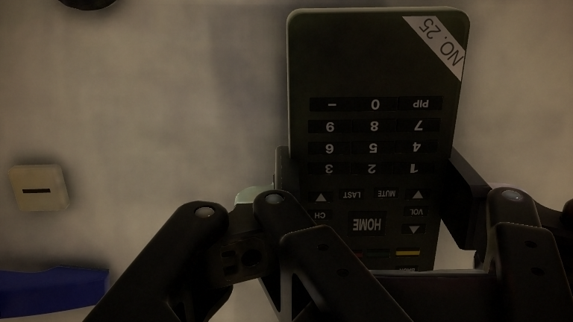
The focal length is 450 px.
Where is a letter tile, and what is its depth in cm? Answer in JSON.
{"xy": [27, 189], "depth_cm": 18.2}
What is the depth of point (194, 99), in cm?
17.3
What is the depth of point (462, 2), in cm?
15.9
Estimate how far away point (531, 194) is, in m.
0.192
